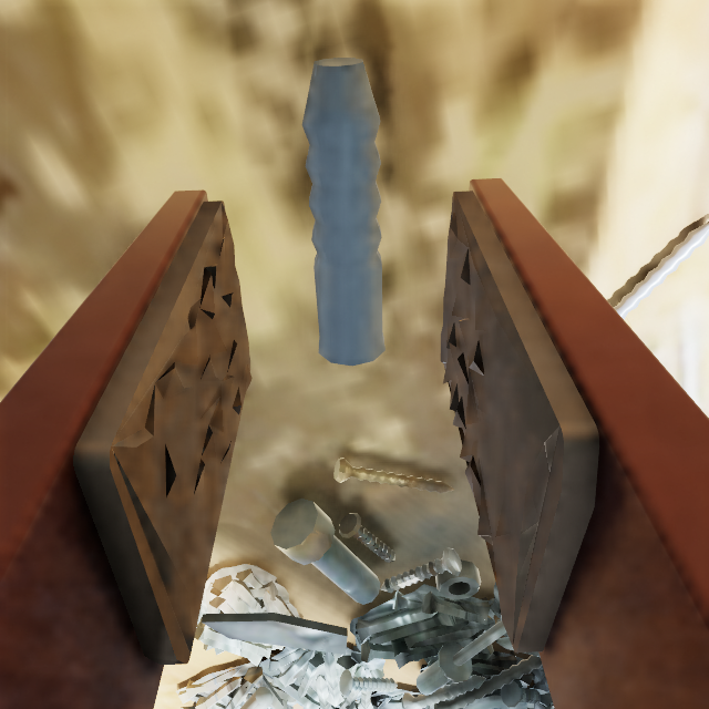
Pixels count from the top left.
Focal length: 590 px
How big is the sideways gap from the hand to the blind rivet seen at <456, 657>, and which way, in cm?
right 2.5 cm
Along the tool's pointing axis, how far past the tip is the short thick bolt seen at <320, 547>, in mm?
~10 mm
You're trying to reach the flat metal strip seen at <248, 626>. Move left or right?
left
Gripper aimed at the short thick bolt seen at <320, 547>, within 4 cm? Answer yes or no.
no
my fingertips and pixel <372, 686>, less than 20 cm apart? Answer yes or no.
yes
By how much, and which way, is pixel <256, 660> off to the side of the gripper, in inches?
left 0.9 in
